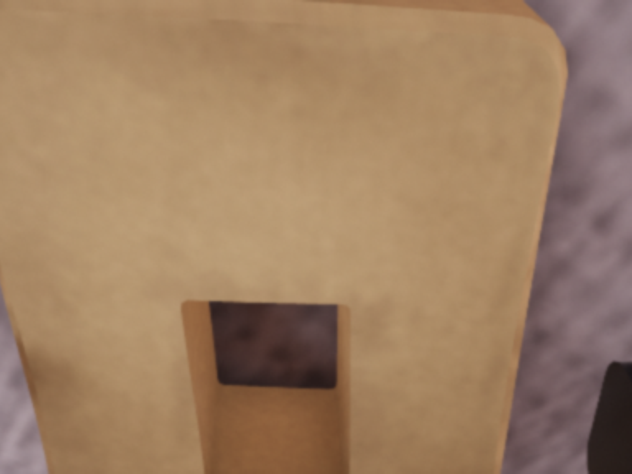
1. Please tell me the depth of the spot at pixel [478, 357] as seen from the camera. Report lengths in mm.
The spot at pixel [478, 357] sits about 110 millimeters away.
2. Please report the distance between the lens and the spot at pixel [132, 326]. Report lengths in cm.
The camera is 10.7 centimeters from the spot at pixel [132, 326].
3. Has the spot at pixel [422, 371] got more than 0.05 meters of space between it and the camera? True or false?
True
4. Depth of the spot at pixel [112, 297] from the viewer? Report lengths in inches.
That's 4.1 inches.
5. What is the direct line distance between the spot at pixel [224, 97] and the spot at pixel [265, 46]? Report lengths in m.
They're about 0.008 meters apart.
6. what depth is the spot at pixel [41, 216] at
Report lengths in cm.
About 9.8 centimeters.
